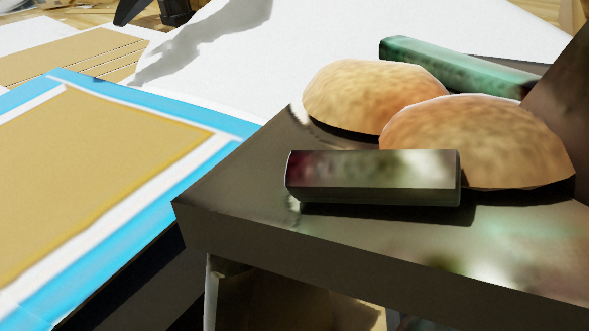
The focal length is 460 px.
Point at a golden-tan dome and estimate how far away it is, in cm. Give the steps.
Location: (519, 148)
Endpoints: (387, 123), (569, 159)
Apparent size = sqrt((569 - 387)^2 + (159 - 123)^2) = 186 px
True size: about 6.2 cm
Distance from the camera = focal length * true size / apparent size = 460 * 6.2 / 186 = 15.3 cm
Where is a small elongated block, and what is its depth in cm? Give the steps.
Location: (427, 176)
Endpoints: (284, 178), (460, 178)
Apparent size = 460 - 284 = 176 px
True size: about 5.4 cm
Distance from the camera = focal length * true size / apparent size = 460 * 5.4 / 176 = 14.1 cm
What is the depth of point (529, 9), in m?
1.066
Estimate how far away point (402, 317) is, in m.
0.350
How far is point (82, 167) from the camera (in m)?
0.289
